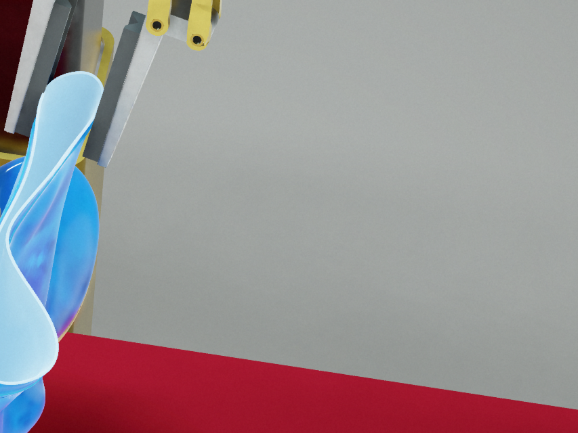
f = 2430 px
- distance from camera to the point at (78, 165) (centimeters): 167
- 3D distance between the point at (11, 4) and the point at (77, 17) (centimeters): 4
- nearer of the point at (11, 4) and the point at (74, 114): point at (74, 114)
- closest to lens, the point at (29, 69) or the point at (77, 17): point at (29, 69)
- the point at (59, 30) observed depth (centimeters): 106
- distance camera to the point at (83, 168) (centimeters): 168
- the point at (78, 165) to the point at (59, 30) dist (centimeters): 61
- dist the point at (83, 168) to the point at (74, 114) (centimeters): 56
